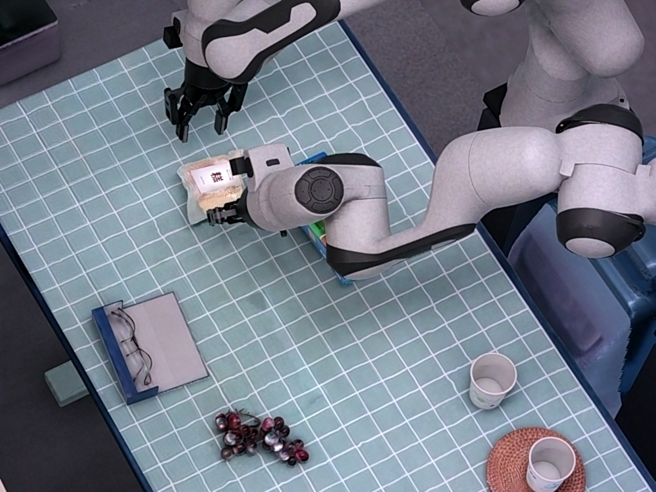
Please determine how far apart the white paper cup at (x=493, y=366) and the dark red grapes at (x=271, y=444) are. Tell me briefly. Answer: That's roughly 37 centimetres.
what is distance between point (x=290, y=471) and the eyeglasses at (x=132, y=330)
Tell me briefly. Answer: About 33 centimetres.
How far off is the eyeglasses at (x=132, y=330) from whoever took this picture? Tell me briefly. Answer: 324 centimetres, roughly.
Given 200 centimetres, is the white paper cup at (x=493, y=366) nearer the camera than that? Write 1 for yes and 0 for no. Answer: 0
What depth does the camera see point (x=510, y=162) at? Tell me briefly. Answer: I'd estimate 283 centimetres.
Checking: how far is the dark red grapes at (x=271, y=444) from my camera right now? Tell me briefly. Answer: About 315 centimetres from the camera.
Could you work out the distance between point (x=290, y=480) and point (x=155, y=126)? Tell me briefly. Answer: It's about 66 centimetres.
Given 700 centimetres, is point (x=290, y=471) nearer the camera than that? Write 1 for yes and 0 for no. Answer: 1
